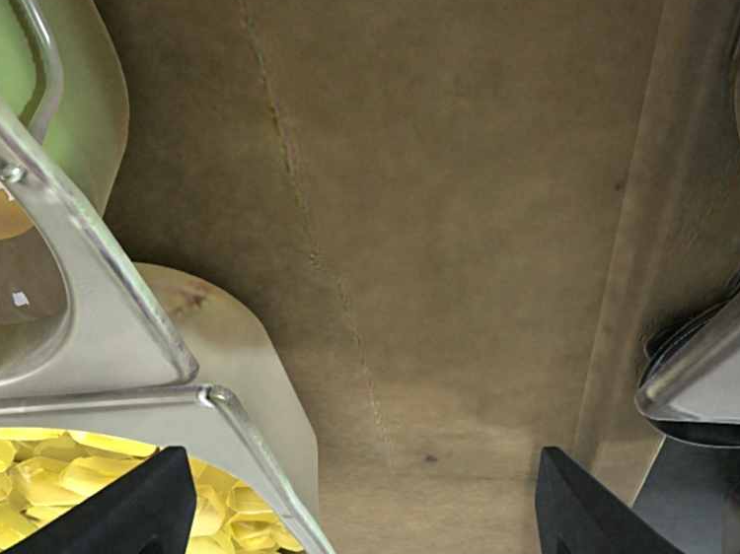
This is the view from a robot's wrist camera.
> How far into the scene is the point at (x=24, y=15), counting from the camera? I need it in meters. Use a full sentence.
Relative to the camera, the point at (x=24, y=15) sits at a depth of 0.148 m.
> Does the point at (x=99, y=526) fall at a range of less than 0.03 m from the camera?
no
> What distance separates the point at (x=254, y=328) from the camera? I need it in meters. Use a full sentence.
The distance between the lens and the point at (x=254, y=328) is 0.284 m.
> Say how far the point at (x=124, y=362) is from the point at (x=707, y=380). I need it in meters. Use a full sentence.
In the real scene, the point at (x=124, y=362) and the point at (x=707, y=380) are separated by 0.161 m, point to point.
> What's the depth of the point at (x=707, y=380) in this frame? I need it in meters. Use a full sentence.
The camera is separated from the point at (x=707, y=380) by 0.128 m.
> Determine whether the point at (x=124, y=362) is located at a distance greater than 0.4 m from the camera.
no
